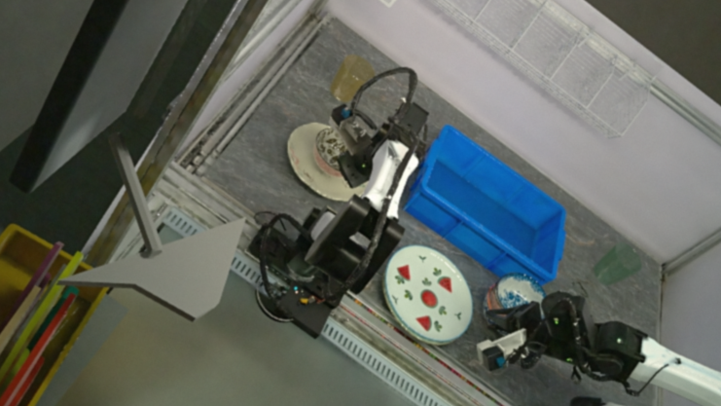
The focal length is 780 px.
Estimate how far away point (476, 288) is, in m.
1.68
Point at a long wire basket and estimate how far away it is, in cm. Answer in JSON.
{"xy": [471, 22], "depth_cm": 177.1}
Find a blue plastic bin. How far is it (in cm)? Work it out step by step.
Pixel: (488, 193)
Edge pixels: (421, 164), (558, 261)
Apparent size = √((558 − 421)² + (261 − 164)²) = 168 px
Physical size ≈ 37.5 cm
Distance = focal length × physical size ÷ apparent size = 780 × 37.5 ÷ 168 = 174.1 cm
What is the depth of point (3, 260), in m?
1.18
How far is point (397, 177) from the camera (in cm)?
117.6
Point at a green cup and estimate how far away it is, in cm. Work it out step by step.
Pixel: (611, 270)
Edge pixels: (598, 280), (635, 252)
Apparent size = √((635 − 598)² + (280 − 252)²) = 46 px
Physical size ≈ 11.4 cm
Distance = focal length × physical size ÷ apparent size = 780 × 11.4 ÷ 46 = 193.3 cm
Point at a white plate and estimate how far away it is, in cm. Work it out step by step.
Pixel: (435, 297)
Edge pixels: (399, 249), (457, 337)
Apparent size = √((457 − 399)² + (337 − 249)²) = 105 px
Physical size ≈ 20.7 cm
Distance = focal length × physical size ÷ apparent size = 780 × 20.7 ÷ 105 = 153.8 cm
